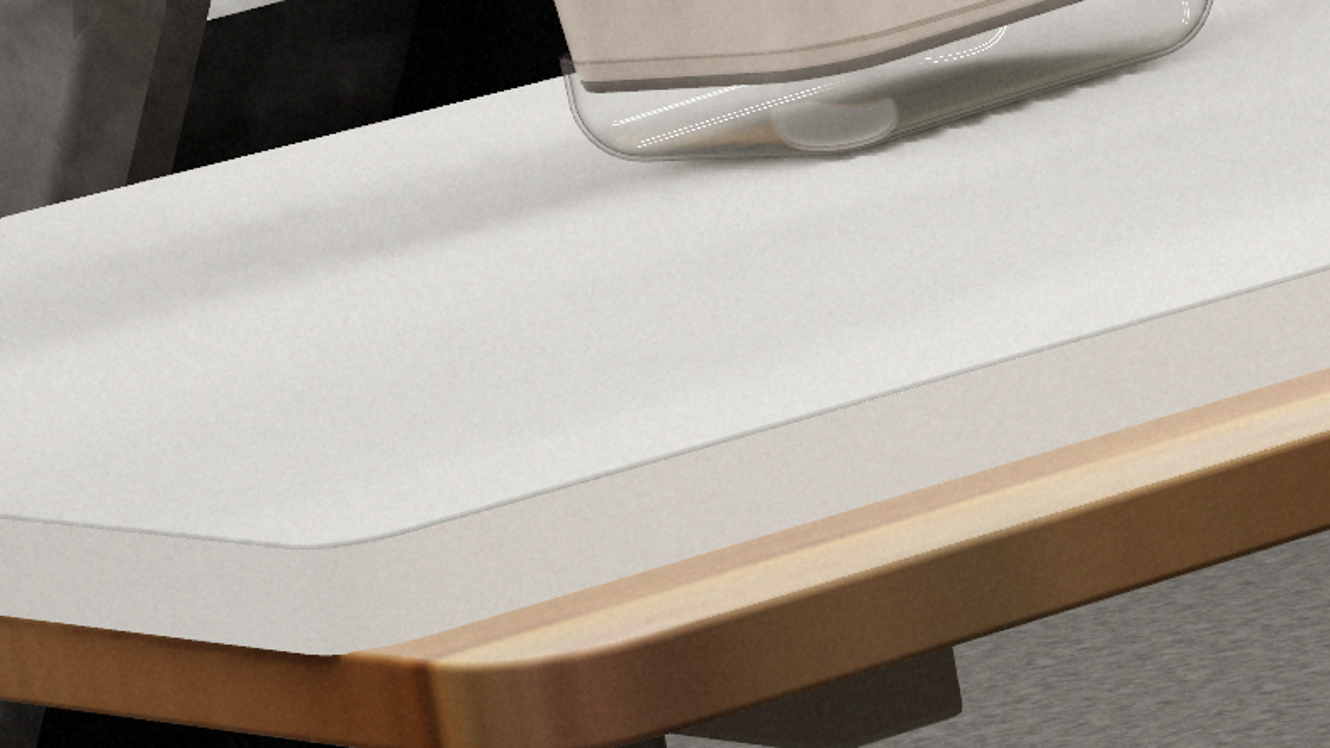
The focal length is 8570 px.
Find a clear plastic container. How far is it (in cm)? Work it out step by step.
Location: (1035, 38)
Endpoints: (578, 126), (1212, 2)
Size in pixels = √((1212 - 578)² + (126 - 2)²) = 646 px
Physical size ≈ 14.1 cm
Distance = focal length · physical size / size in pixels = 8570 · 14.1 / 646 = 187.1 cm
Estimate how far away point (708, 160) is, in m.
1.831
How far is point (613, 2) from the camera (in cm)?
181.4
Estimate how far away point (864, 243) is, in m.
1.666
